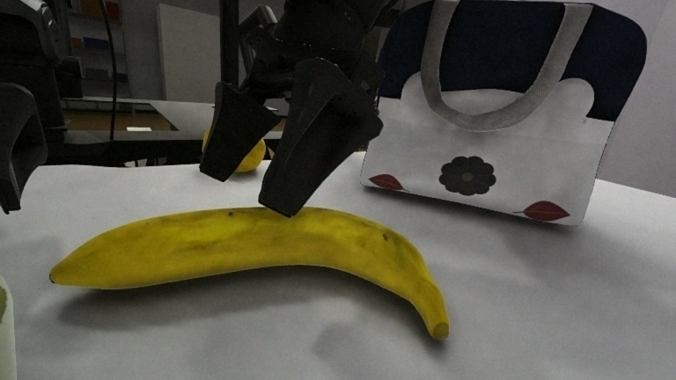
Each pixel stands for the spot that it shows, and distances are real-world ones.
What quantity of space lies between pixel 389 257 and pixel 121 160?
1.834 ft

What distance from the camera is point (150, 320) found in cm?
14.2

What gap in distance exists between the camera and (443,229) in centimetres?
28.0

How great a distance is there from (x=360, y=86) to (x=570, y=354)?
0.17 meters

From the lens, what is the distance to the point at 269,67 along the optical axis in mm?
206

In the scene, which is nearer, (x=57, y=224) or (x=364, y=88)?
(x=364, y=88)

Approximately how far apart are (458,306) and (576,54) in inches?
9.87

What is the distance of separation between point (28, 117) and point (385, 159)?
0.953 ft

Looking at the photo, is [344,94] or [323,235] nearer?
[344,94]

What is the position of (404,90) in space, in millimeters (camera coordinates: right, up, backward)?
(73, 110, -325)

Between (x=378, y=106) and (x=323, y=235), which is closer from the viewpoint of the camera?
(x=323, y=235)

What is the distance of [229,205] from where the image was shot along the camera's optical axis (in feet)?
0.91

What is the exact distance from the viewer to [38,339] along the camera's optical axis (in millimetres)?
126

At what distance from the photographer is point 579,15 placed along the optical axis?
0.795ft

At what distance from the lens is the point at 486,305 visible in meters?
0.18

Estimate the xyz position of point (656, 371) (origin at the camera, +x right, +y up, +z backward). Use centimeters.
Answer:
(15.8, -9.1, -14.8)

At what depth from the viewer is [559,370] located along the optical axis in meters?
0.14
